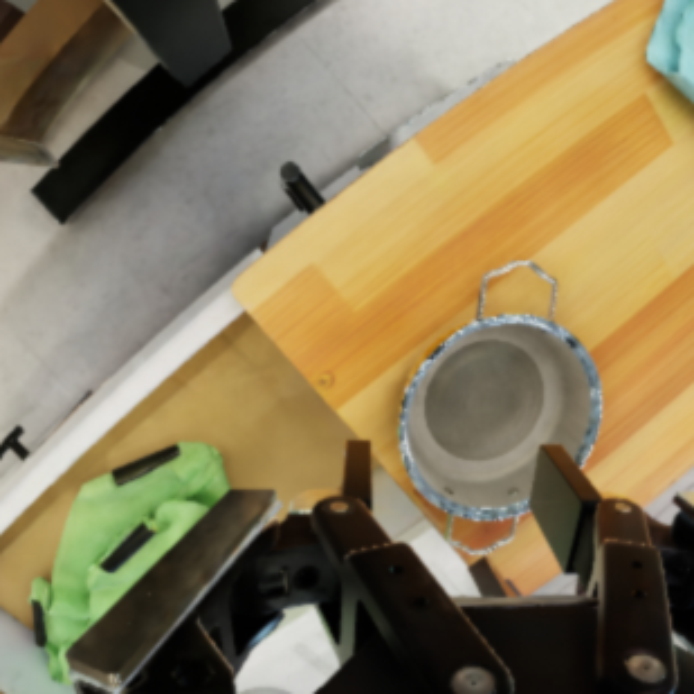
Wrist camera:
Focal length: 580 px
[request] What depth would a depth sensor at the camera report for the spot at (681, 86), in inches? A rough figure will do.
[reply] 9 inches
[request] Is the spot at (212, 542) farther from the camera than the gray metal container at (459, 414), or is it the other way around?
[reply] the gray metal container at (459, 414)
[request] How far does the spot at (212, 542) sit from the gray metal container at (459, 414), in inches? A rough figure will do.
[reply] 8 inches
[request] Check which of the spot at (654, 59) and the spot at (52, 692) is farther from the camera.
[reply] the spot at (52, 692)
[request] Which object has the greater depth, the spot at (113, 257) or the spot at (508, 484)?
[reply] the spot at (113, 257)
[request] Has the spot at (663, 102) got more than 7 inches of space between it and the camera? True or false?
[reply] true
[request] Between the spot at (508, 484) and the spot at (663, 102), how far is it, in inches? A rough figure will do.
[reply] 8 inches
